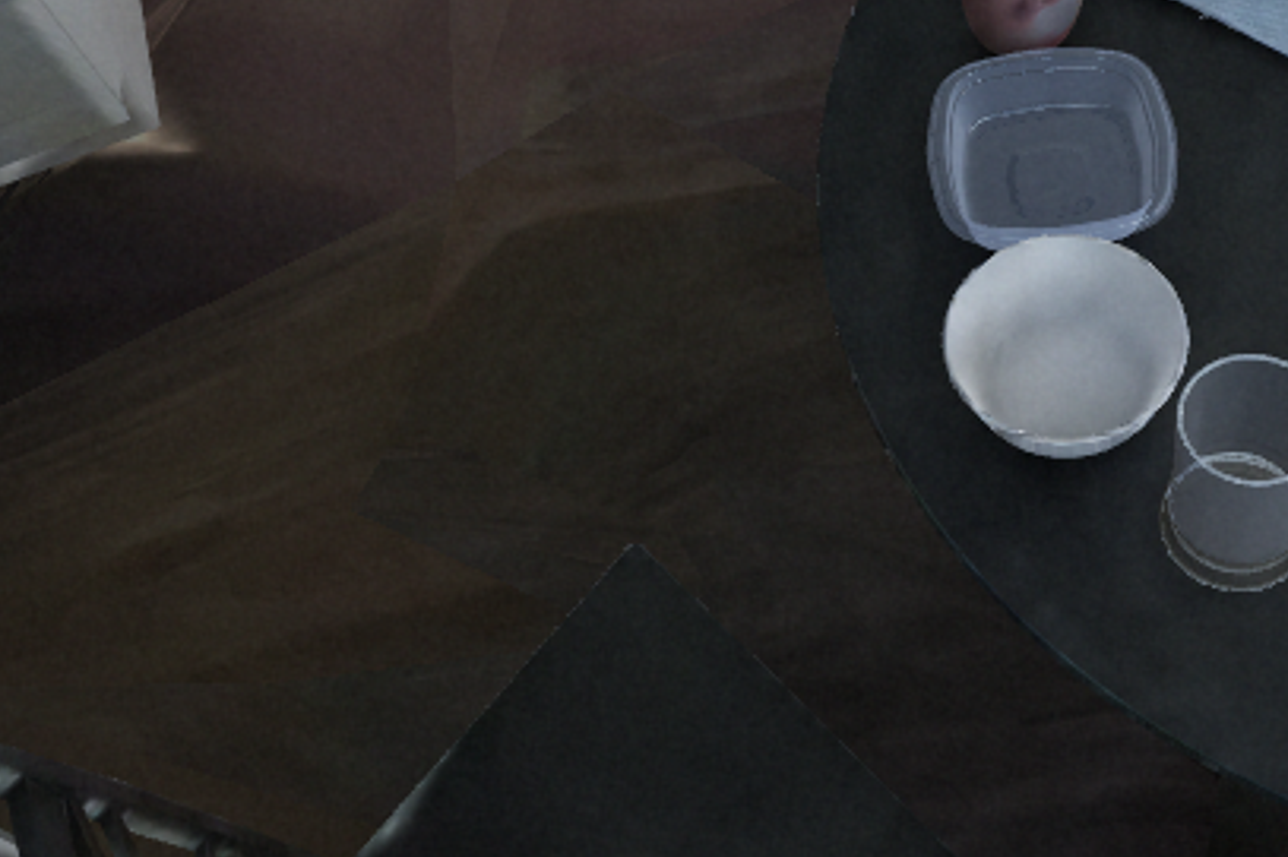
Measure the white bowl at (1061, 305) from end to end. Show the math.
True span ~ 15.9 cm
Opposite edges: (984, 259), (1145, 420)
Apparent span = sqrt((1145 - 984)**2 + (420 - 259)**2) = 228 px
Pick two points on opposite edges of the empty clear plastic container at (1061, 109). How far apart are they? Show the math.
True span ~ 17.8 cm
Opposite edges: (927, 156), (1176, 135)
Apparent span = sqrt((1176 - 927)**2 + (156 - 135)**2) = 250 px
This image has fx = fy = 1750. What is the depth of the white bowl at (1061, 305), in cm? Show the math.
Depth = focal length * true span / apparent span = 1750 * 15.9 / 228 = 122.0 cm
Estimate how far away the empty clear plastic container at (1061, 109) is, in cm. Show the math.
Depth = focal length * true span / apparent span = 1750 * 17.8 / 250 = 124.6 cm
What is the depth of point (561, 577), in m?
2.055
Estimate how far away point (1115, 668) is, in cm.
112.2
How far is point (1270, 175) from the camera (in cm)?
128.4
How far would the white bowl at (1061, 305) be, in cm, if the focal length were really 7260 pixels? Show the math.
Depth = focal length * true span / apparent span = 7260 * 15.9 / 228 = 506.3 cm
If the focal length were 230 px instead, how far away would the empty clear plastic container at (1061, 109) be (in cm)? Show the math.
Depth = focal length * true span / apparent span = 230 * 17.8 / 250 = 16.4 cm
